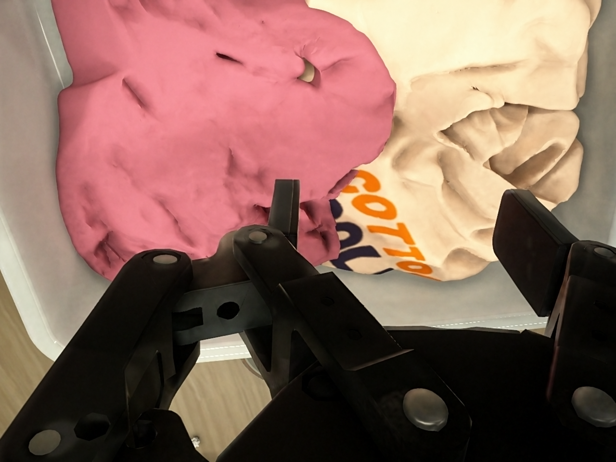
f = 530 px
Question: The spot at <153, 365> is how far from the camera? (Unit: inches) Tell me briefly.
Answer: Close to 4.0 inches.

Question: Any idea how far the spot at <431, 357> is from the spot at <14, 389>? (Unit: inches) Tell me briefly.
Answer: Roughly 18.7 inches in a straight line.

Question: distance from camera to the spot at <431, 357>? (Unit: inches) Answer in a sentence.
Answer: It's roughly 3.6 inches from the lens.

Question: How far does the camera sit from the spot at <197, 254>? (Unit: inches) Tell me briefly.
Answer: About 13.5 inches from the camera.

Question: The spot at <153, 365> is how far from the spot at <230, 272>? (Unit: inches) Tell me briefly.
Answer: About 1.1 inches.

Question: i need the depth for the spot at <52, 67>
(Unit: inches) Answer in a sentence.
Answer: It's roughly 12.9 inches from the lens.

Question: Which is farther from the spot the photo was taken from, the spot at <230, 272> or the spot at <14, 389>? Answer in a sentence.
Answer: I'd go with the spot at <14, 389>.

